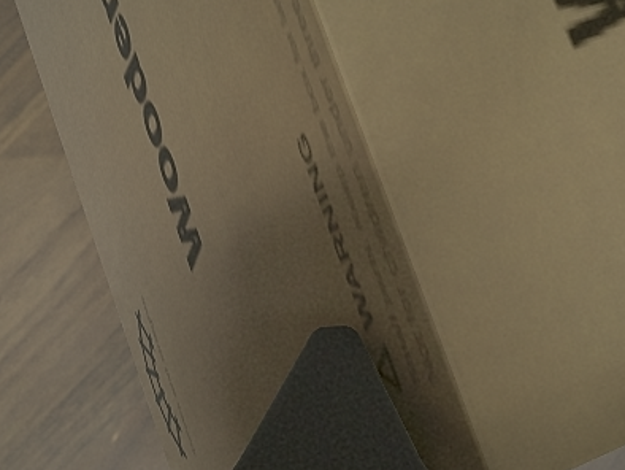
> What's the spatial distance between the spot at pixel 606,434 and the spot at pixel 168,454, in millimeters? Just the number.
139
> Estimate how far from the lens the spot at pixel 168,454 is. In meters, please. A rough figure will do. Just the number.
0.22
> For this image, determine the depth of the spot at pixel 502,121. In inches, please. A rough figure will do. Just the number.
4
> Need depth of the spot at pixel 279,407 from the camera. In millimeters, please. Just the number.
90
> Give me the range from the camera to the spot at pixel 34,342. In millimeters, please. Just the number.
292
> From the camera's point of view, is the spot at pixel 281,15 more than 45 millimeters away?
yes
